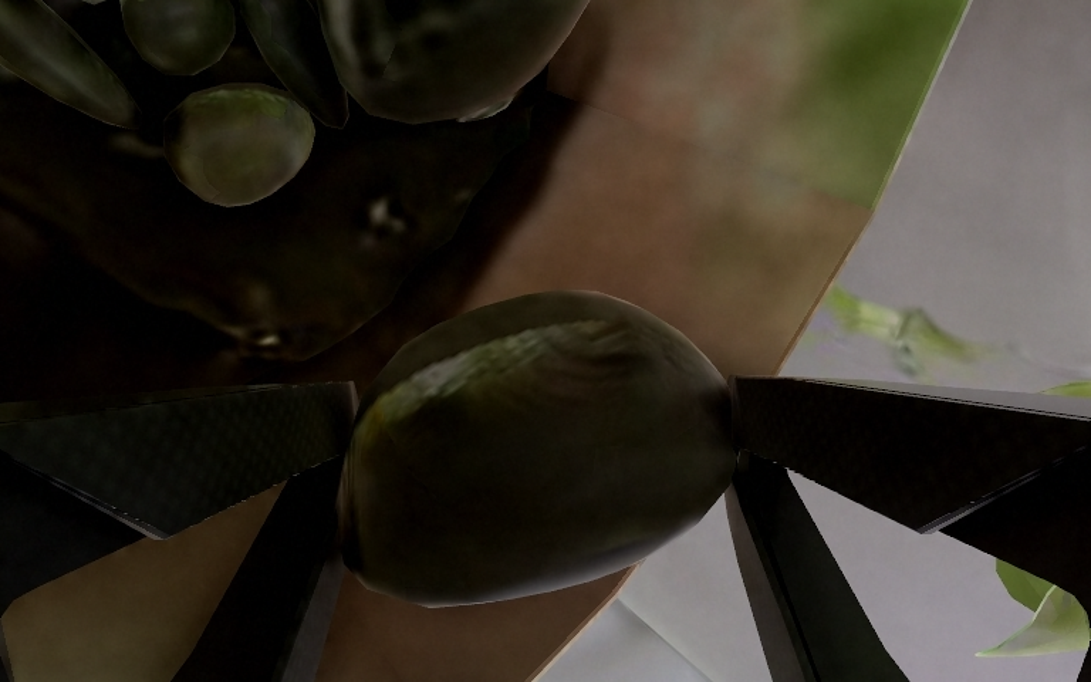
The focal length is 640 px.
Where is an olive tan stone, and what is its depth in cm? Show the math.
Location: (228, 132)
Edges: (239, 84), (239, 206)
Span in pixels = 206 - 84 = 122 px
True span: about 1.8 cm
Distance = focal length * true span / span in pixels = 640 * 1.8 / 122 = 9.4 cm
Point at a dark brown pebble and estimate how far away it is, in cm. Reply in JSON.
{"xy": [489, 500], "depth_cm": 6.5}
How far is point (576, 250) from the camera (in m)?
0.139
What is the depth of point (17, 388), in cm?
10.5
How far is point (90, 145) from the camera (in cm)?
9.3
